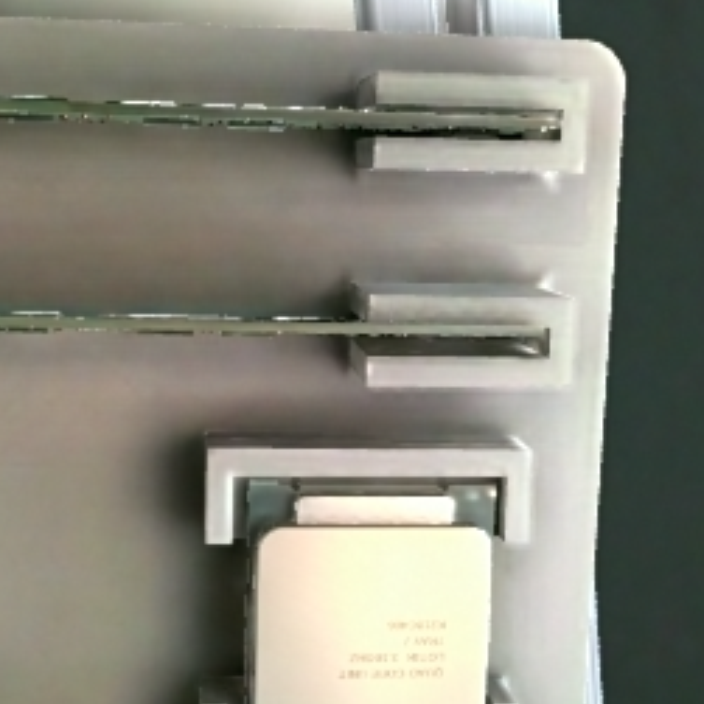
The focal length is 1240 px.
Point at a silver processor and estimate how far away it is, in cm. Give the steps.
Location: (394, 685)
Endpoints: (247, 622), (488, 622)
Span in the image = 488 − 247 = 241 px
True span ≈ 4.3 cm
Depth = focal length × true span ÷ span in the image = 1240 × 4.3 ÷ 241 = 22.1 cm
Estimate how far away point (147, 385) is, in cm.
22.8
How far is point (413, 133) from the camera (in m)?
0.226
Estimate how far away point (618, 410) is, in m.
1.112
